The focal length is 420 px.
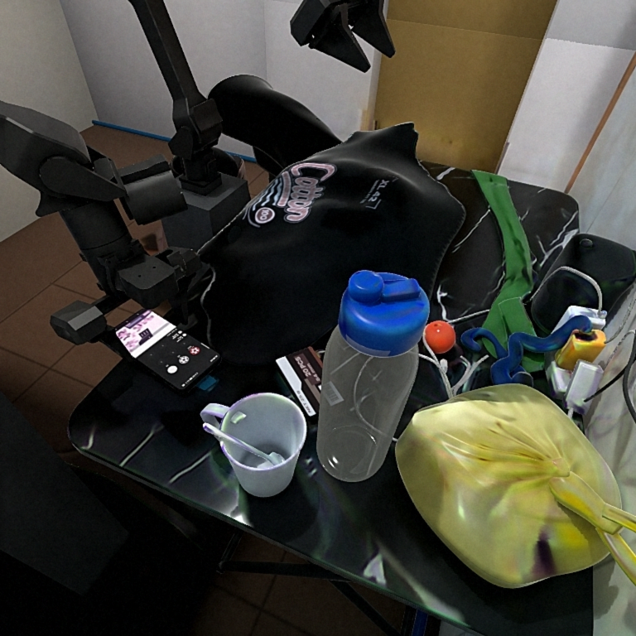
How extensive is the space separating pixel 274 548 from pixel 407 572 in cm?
69.2

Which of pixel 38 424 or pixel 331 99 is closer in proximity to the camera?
pixel 38 424

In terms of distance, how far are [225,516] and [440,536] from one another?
215 millimetres

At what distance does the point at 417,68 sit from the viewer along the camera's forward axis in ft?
6.169

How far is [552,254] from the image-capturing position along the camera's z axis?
2.517 ft

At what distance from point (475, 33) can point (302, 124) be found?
48.09 inches

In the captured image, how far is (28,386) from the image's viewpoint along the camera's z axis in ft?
4.188

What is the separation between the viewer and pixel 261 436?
1.545 ft

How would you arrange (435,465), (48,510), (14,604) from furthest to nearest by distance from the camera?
(14,604) > (48,510) > (435,465)

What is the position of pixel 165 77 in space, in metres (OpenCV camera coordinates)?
(-0.269, -0.424, 0.734)

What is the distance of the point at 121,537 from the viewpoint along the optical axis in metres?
0.959

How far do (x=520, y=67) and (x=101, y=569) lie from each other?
87.84 inches

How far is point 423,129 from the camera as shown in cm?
204.5

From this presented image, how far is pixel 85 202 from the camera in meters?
0.441

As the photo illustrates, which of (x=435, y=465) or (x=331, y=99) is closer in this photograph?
(x=435, y=465)

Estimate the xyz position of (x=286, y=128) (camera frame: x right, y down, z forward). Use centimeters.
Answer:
(-7.6, -46.6, 102.6)

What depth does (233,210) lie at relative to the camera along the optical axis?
0.905 m
